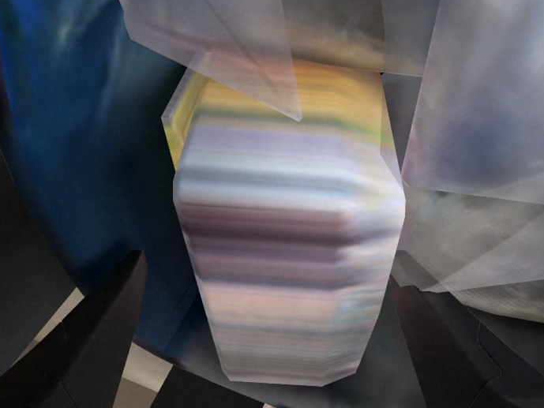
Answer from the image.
Question: Does the surface at (167,91) lie on the left-hand or right-hand side of the gripper?
Answer: left

Question: Along the gripper's pointing direction, how far is the fingertip plane from the surface at (183,104) (millimeters)? Leave out the unit.
Answer: 13

Question: Would the tool's pointing direction hit within 35 mm of the surface at (183,104)?
Answer: no

Question: how far forward along the gripper's pointing direction is the surface at (167,91) relative to the finger tips
Answer in millimeters. Leave out the unit.
Answer: 39

Question: fingertips to the surface at (397,320), forward component along the approach axis only (millimeters)? Leave out the unit.
Answer: 7

